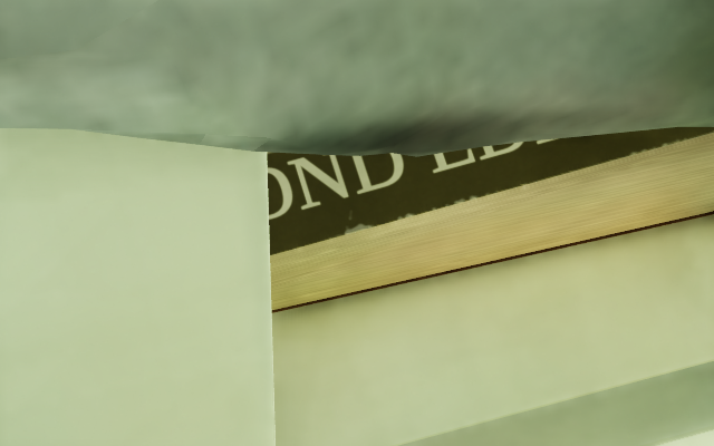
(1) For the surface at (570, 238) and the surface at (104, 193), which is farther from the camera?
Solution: The surface at (570, 238).
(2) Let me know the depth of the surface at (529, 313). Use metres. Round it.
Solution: About 0.35 meters.
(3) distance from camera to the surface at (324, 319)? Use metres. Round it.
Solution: About 0.35 meters.
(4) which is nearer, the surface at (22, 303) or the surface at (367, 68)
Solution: The surface at (367, 68).
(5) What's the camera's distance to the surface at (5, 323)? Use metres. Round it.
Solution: About 0.22 meters.
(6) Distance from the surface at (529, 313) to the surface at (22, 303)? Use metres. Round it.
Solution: About 0.15 meters.
